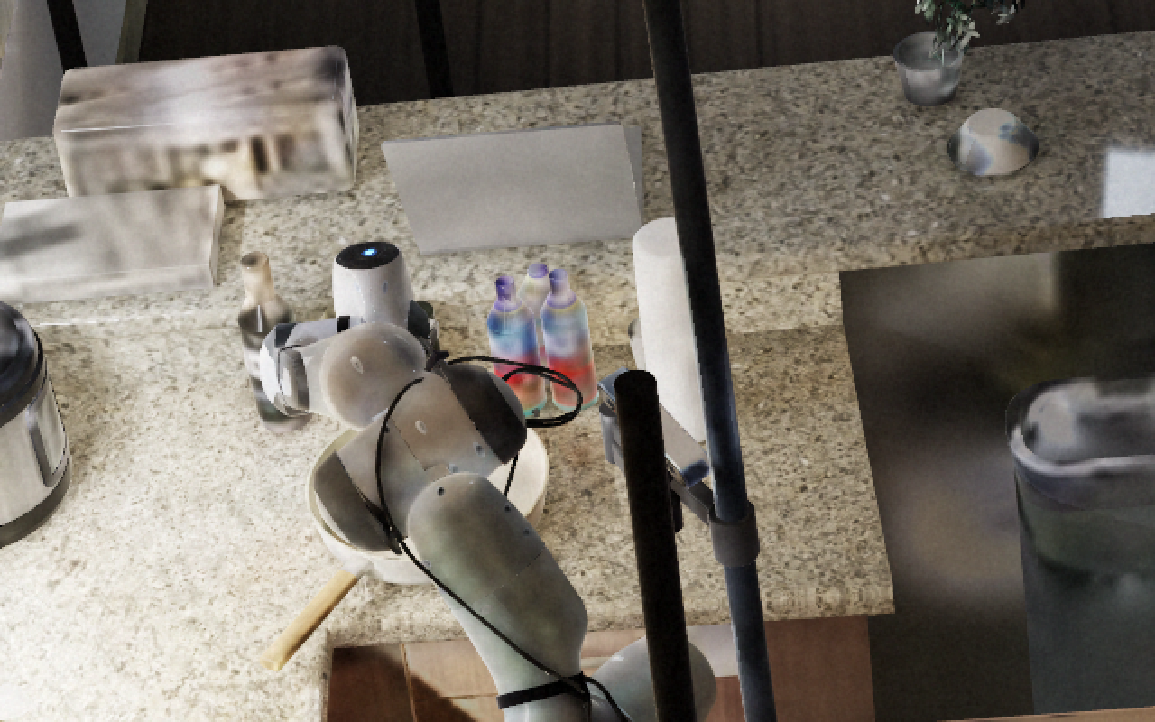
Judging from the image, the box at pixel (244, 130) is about 0.38 m long.
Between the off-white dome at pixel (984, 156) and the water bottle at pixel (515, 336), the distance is 0.63 m.
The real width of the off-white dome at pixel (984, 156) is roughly 0.09 m.
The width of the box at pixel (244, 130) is 0.17 m.
